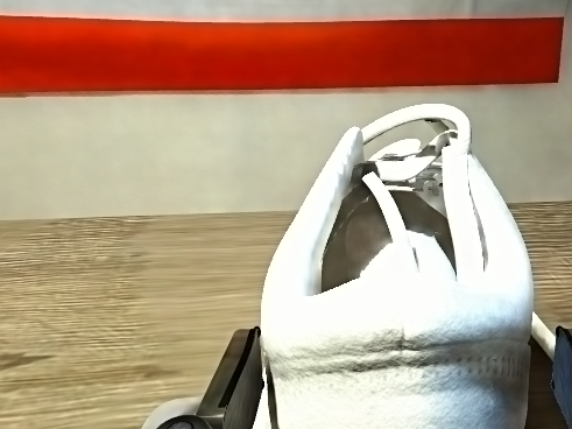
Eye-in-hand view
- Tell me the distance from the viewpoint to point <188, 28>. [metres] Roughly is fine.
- The z-distance from the camera to point <188, 28> is 0.87 m.
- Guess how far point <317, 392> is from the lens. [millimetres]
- In camera coordinates, point <317, 392> has a depth of 137 mm.
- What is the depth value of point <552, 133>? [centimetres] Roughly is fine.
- The distance between the lens and point <552, 133> is 95 cm.
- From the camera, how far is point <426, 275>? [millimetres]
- Point <426, 275> appears at a camera distance of 124 mm.
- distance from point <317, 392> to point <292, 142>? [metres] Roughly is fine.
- As the crow flies, point <317, 392> to point <292, 142> is 0.84 m.
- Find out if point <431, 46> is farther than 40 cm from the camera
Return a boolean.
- True
